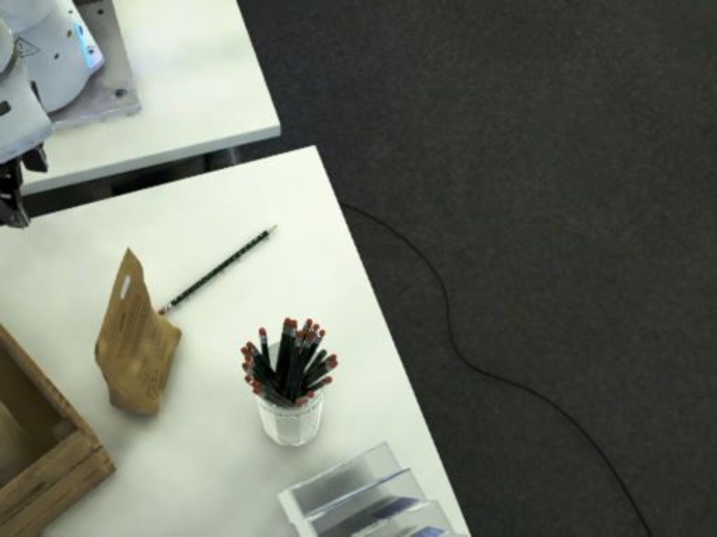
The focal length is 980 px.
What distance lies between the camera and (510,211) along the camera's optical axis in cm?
215.6

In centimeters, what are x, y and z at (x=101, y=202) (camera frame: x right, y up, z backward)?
(-33.4, 8.6, -126.9)

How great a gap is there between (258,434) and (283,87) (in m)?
1.33

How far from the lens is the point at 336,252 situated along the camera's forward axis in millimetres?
1247

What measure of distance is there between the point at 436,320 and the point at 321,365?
3.400 feet

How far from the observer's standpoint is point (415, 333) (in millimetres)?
2004

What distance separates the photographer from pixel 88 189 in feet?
6.31

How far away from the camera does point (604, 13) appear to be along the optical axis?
8.048 ft

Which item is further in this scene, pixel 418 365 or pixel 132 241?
pixel 418 365

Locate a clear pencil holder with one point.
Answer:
[303, 430]

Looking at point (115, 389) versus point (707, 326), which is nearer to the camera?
point (115, 389)

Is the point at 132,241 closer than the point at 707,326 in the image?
Yes

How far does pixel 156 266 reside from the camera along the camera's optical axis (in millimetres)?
1227

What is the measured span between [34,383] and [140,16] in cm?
56.8

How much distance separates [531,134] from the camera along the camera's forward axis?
226.1 cm

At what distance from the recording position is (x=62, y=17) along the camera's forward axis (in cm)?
123.6

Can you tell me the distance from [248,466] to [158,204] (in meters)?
0.37

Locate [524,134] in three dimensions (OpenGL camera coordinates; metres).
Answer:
(0.384, 0.310, -2.260)
